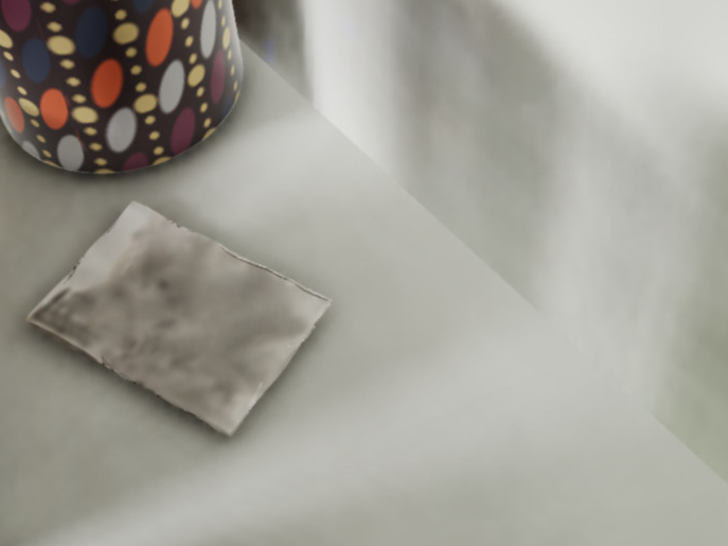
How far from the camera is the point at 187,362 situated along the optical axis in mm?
277

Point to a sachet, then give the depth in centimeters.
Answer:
(214,357), 27.8 centimeters

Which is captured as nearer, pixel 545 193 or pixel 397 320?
pixel 545 193

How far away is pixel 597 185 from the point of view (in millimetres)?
235

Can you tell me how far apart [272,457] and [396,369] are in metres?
0.037

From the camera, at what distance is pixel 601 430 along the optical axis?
26.6 centimetres

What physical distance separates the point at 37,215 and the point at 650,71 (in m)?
0.179

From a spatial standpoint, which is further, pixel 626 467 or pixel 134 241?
pixel 134 241

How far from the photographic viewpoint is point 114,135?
0.307 m

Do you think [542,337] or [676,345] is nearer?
[676,345]

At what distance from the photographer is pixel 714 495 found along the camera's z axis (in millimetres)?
255

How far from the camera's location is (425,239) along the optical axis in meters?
0.302

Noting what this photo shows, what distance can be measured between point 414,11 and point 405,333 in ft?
0.256

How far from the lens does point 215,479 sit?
0.263 metres

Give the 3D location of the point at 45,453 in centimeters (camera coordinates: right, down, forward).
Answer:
(-7.5, 4.2, 26.9)

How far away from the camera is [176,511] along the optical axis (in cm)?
25.8

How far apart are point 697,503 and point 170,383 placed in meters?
0.124

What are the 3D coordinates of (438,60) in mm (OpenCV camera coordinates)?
(17, -48, 261)
